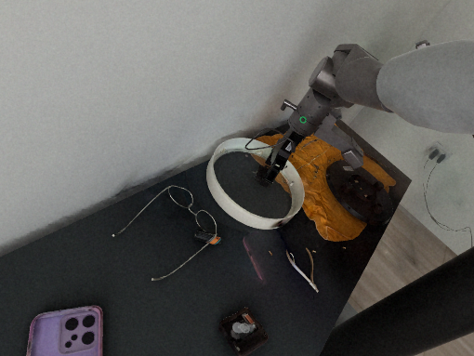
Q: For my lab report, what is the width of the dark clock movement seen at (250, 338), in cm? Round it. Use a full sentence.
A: Measured across, the dark clock movement seen at (250, 338) comes to 6 centimetres.
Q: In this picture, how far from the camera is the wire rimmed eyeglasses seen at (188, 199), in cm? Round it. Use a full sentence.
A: As far as I can tell, the wire rimmed eyeglasses seen at (188, 199) are 57 centimetres from the camera.
